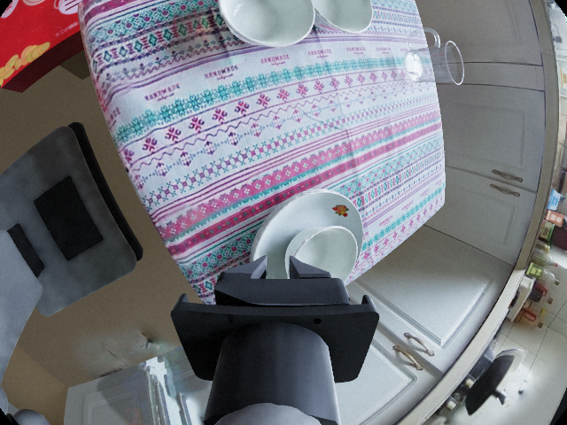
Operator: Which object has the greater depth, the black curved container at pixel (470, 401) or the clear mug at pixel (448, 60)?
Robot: Farther: the black curved container
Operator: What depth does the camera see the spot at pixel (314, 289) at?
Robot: The depth is 11.7 centimetres.
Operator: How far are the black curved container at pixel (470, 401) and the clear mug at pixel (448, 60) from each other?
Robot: ~102.2 centimetres
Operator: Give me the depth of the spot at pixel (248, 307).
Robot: Estimated at 10.3 centimetres.
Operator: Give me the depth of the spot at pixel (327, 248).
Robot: 33.8 centimetres.
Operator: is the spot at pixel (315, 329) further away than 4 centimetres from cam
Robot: yes
